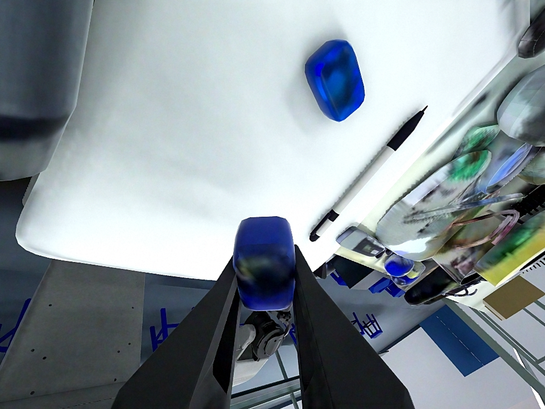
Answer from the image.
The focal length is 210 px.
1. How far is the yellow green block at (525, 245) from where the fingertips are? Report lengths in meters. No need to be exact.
0.32 m
